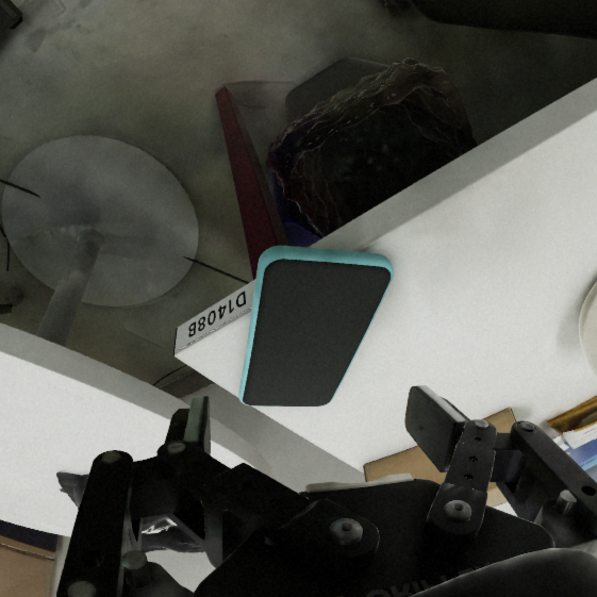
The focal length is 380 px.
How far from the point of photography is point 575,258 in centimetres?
21.9

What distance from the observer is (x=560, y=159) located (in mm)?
166

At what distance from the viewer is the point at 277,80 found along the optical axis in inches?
30.34

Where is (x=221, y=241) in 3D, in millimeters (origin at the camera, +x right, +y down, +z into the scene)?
(-215, -164, 1064)

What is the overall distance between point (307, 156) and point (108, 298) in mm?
829

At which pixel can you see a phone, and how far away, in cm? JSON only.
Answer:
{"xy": [322, 302], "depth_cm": 20.4}

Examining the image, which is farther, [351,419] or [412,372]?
[351,419]

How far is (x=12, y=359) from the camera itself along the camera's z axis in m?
0.215

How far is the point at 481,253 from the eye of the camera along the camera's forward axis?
0.679 ft

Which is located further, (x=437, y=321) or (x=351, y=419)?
(x=351, y=419)

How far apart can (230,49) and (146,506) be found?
0.862m

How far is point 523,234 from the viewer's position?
0.200 meters

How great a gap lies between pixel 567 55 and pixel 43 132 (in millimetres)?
1416

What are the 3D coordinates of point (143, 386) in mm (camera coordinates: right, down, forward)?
(-125, 72, 287)

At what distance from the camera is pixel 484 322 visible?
25.4cm

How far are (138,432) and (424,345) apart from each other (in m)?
0.249

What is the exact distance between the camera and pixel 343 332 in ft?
0.734

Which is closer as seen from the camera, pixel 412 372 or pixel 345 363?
pixel 345 363
